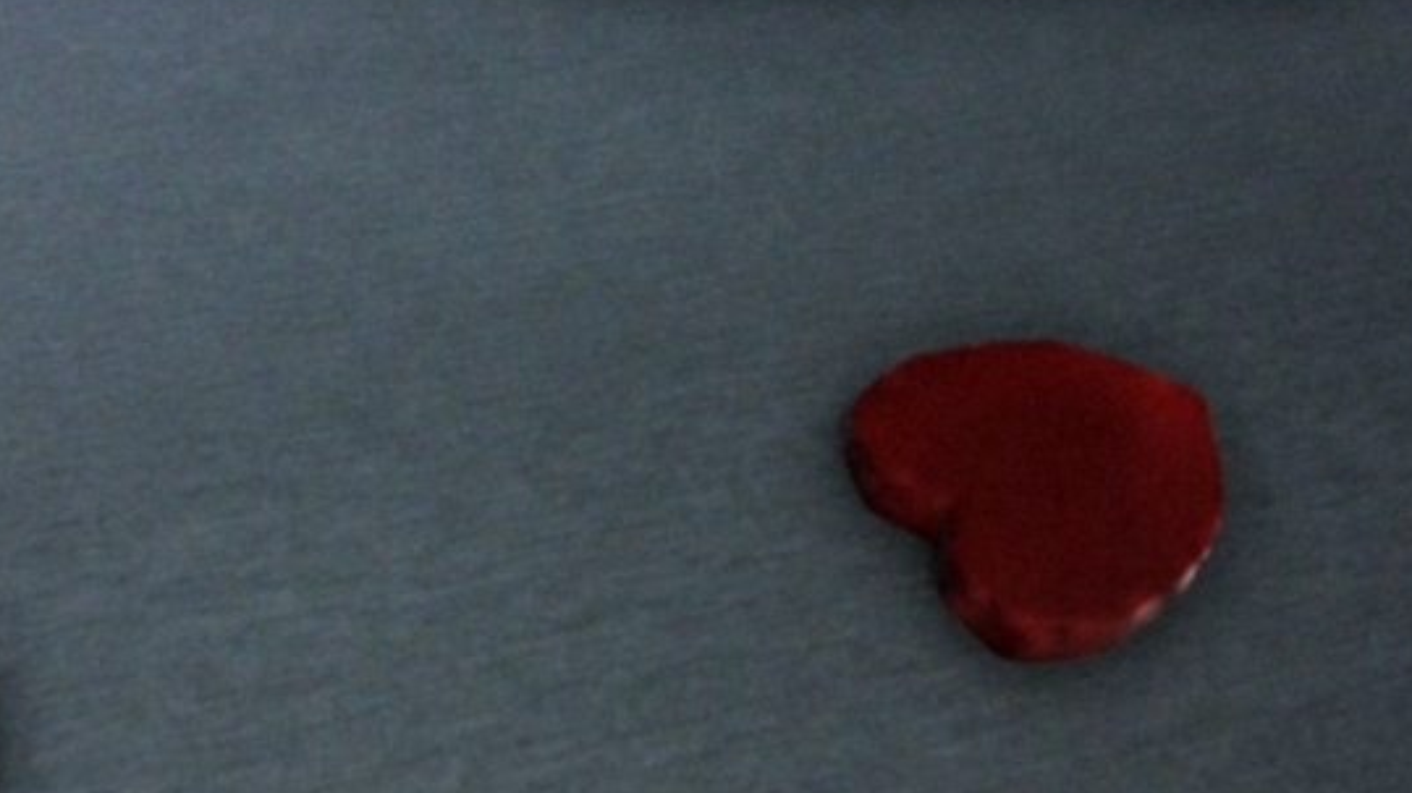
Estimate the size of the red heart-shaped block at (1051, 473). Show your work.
Actual size: about 5.9 cm
Edge pixels: (952, 348), (1160, 612)
Size in the image = sqrt((1160 - 952)^2 + (612 - 348)^2) = 336 px
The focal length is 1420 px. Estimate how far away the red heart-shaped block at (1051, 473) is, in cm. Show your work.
Distance = focal length * actual size / size in the image = 1420 * 5.9 / 336 = 24.9 cm
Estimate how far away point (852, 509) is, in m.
0.255
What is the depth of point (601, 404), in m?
0.268
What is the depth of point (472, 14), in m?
0.338
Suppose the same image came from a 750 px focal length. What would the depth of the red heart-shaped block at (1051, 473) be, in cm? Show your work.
Distance = focal length * actual size / size in the image = 750 * 5.9 / 336 = 13.2 cm
